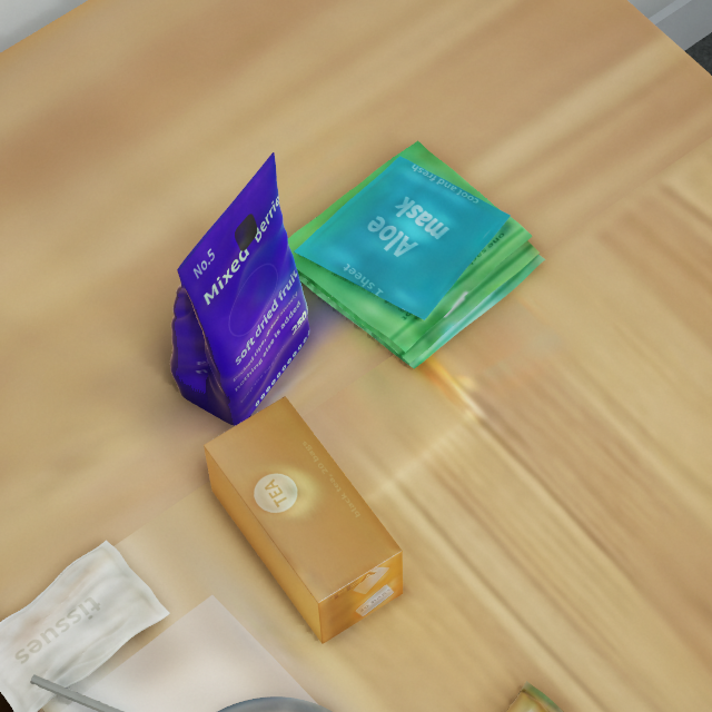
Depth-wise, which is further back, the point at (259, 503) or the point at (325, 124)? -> Between the point at (325, 124) and the point at (259, 503), the one that lies farther from the camera is the point at (325, 124).
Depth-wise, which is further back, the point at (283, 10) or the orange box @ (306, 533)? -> Between the orange box @ (306, 533) and the point at (283, 10), the one that lies farther from the camera is the point at (283, 10).
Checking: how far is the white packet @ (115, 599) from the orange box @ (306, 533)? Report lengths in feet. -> The distance from the white packet @ (115, 599) to the orange box @ (306, 533) is 0.5 ft.
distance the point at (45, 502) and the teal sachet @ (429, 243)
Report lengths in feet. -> The point at (45, 502) and the teal sachet @ (429, 243) sit about 1.2 ft from each other.
